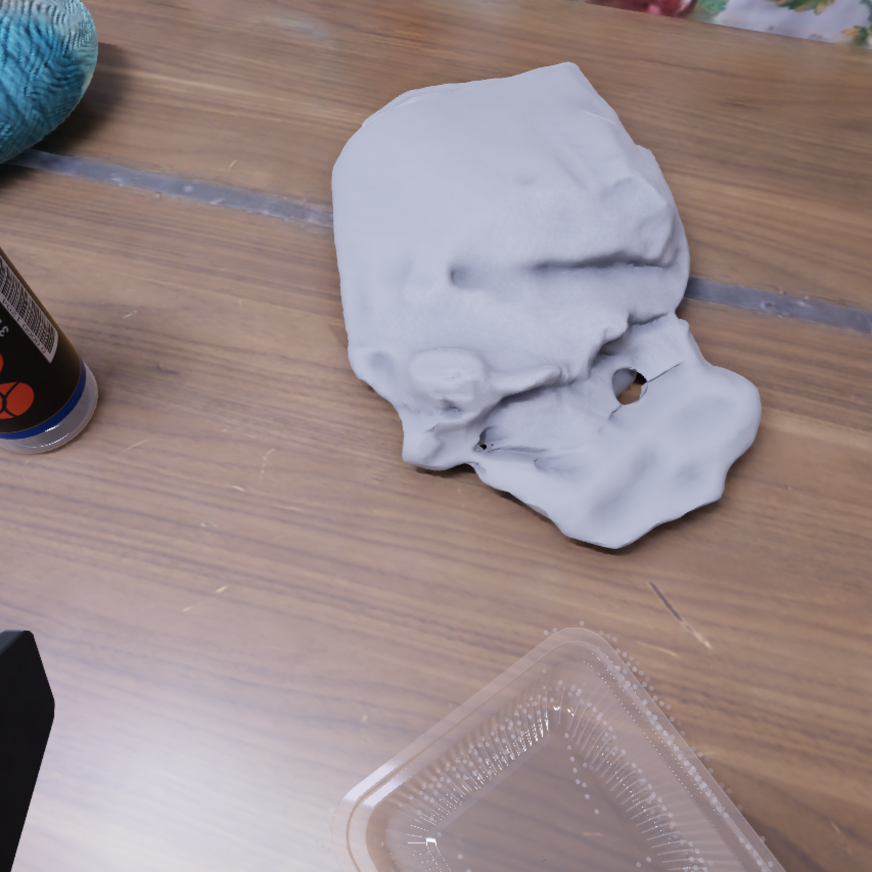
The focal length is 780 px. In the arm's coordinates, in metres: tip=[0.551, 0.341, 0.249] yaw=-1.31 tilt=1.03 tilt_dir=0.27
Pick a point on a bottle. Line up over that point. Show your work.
Bottle: at (4, 330)
Spot straight below the gripper: (434, 778)
Error right in the image ≈ -0.191 m
Error up in the image ≈ 0.172 m
Image right, in the arm's axes = (cos(yaw), sin(yaw)) = (cos(-1.31), sin(-1.31)) = (0.258, -0.966)
Image up, in the arm's axes = (-sin(yaw), cos(yaw)) = (0.966, 0.258)
Move = error right · image right + error up · image up = -0.191 · (0.258, -0.966) + 0.172 · (0.966, 0.258) = (0.117, 0.229) m
Target = tip + move = (0.551, 0.341) + (0.117, 0.229) = (0.668, 0.570) m
Distance to move = √(0.117² + 0.229²) = 0.257 m
Already lined up (within 0.02 m)? 0.257 ≥ 0.02, so no
